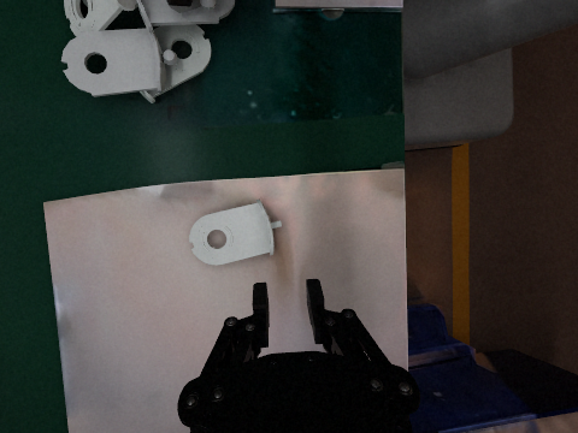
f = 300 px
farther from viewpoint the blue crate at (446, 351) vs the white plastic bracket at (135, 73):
The blue crate.
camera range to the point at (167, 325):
31cm.
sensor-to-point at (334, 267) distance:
33cm.
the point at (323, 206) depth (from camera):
33cm.
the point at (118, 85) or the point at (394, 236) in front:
The point at (118, 85).
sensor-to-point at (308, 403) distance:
11cm.
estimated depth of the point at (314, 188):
32cm.
